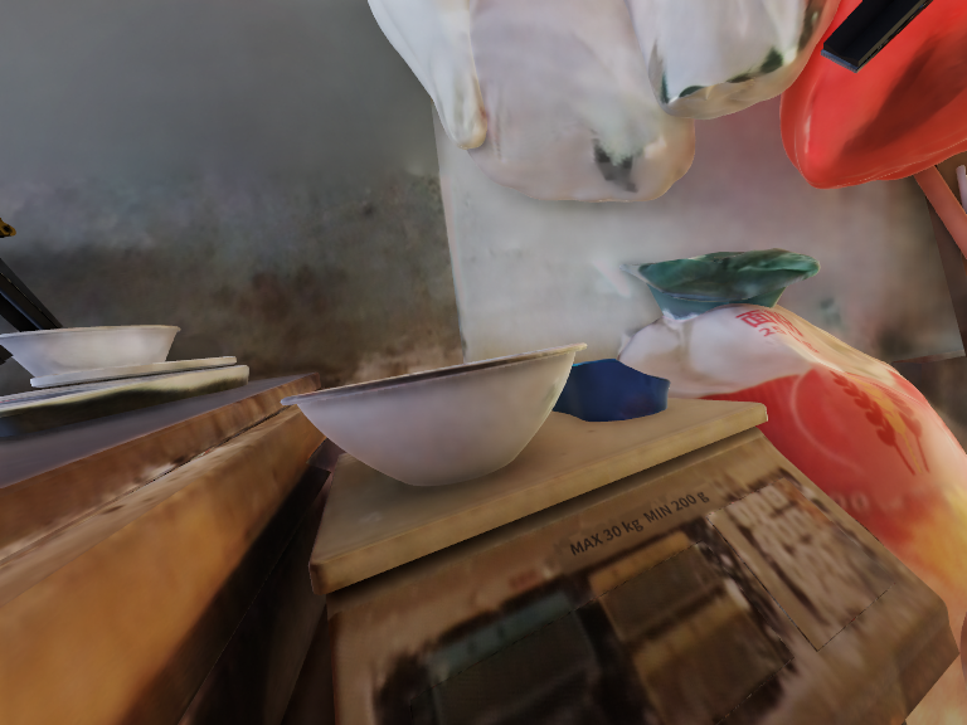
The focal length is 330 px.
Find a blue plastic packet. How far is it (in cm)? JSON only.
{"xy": [603, 395], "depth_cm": 27.3}
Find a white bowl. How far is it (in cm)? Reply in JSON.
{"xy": [365, 418], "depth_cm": 15.5}
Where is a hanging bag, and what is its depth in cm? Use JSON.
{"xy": [447, 47], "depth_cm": 32.8}
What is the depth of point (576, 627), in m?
0.15
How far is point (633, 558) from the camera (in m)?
0.17
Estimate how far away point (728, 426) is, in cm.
22.7
